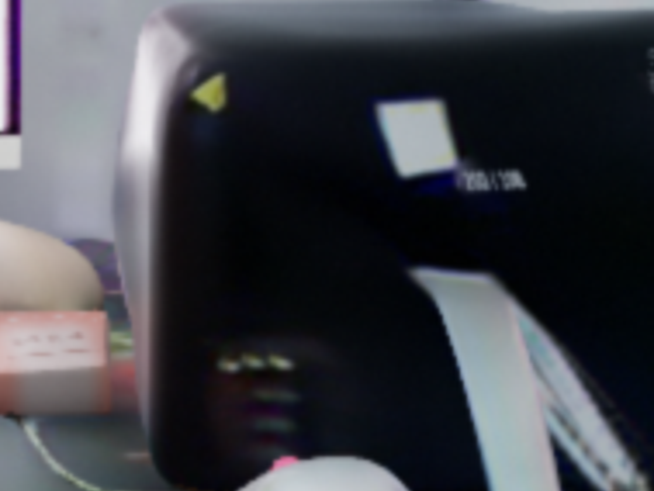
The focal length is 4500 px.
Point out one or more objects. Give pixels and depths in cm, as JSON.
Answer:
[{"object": "black rounded case", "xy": [531, 191], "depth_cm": 174.5}]

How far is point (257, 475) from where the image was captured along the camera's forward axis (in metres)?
1.754

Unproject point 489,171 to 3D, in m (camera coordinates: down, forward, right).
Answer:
(-0.029, 1.743, 0.063)

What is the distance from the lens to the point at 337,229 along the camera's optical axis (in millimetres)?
1741

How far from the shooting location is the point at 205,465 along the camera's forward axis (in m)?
1.755

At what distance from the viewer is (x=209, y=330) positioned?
1.745 meters

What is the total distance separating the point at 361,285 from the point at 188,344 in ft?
0.233

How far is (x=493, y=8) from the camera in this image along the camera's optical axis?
1.863m

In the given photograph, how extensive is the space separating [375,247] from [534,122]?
0.078 meters

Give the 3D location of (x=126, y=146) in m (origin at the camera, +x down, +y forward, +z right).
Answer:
(-0.043, 1.944, -0.087)

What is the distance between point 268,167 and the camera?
1732 mm

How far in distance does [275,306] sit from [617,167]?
0.470ft

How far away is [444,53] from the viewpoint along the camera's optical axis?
1.762 meters

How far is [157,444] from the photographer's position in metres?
1.772

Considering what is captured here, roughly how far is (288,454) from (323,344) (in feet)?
0.150
